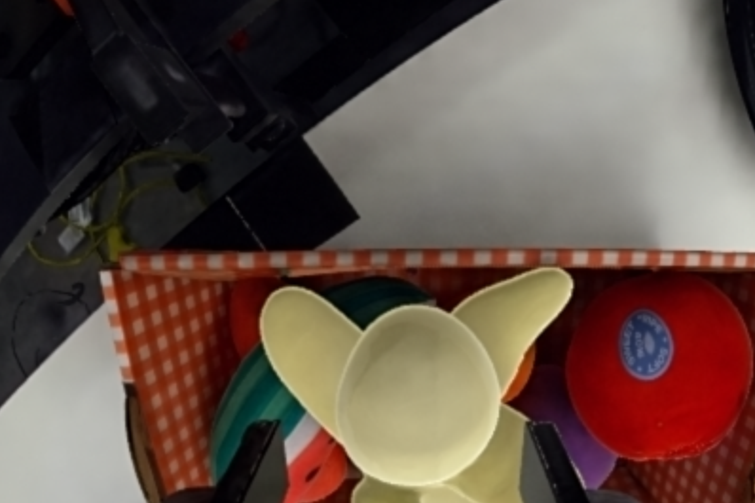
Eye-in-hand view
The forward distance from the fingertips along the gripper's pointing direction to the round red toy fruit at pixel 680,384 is 3.8 cm.
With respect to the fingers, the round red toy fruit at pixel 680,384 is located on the right.
